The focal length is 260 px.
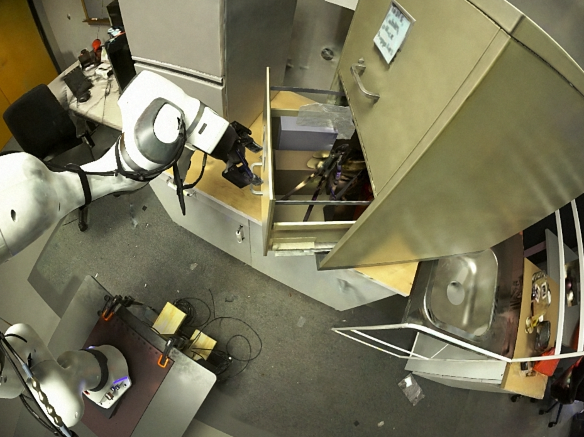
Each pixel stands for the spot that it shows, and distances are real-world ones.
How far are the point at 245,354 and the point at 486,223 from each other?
4.693ft

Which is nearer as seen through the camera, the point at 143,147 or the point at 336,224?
the point at 143,147

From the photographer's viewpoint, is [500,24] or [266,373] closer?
[500,24]

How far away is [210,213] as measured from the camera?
107.6cm

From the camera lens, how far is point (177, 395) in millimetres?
650

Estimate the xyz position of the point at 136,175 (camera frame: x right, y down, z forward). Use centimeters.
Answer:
(-23.9, -6.5, 35.0)

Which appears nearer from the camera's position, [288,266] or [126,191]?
[126,191]

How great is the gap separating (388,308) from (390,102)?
1.62m

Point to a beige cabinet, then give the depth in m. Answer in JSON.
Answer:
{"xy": [539, 133], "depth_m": 0.227}

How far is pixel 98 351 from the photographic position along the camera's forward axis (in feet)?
1.76

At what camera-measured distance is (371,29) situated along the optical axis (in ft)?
1.19

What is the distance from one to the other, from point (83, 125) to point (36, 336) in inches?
55.23

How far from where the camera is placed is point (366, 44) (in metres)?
0.39

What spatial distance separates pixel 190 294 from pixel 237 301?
310mm

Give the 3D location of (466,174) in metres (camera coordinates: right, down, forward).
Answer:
(0.257, -0.065, 0.324)

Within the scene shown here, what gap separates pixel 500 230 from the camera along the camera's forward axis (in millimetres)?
631

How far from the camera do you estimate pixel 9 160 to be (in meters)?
0.15

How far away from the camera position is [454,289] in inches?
38.70
